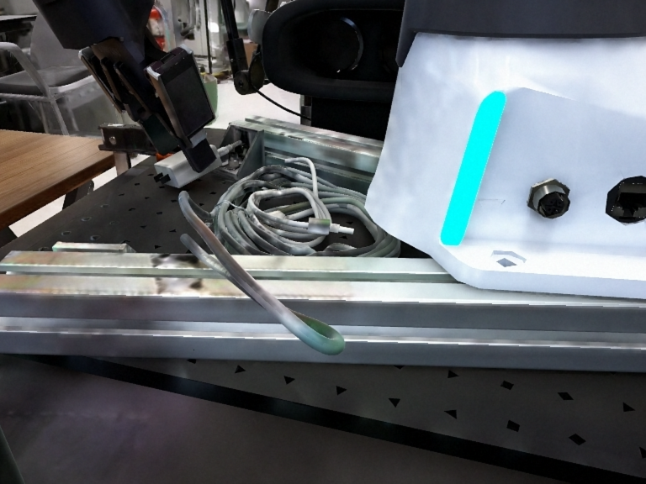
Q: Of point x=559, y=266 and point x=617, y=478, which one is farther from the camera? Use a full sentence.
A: Between point x=617, y=478 and point x=559, y=266, the object deeper in the scene is point x=559, y=266.
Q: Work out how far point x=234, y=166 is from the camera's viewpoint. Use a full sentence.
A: The distance from the camera to point x=234, y=166 comes out to 470 mm.
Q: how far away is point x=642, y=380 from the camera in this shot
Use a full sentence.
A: From where the picture was taken, point x=642, y=380 is about 253 mm away.
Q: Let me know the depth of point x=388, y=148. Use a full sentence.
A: Measured from the camera, point x=388, y=148 is 294 mm away.
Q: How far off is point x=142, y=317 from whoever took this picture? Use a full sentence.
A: Looking through the camera, point x=142, y=317 is about 233 mm away.
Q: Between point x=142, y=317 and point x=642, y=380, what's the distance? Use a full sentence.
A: A string stretched from point x=142, y=317 to point x=642, y=380 would measure 242 mm.
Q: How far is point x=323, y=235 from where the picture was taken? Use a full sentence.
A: The distance from the camera to point x=323, y=235 comes out to 347 mm.
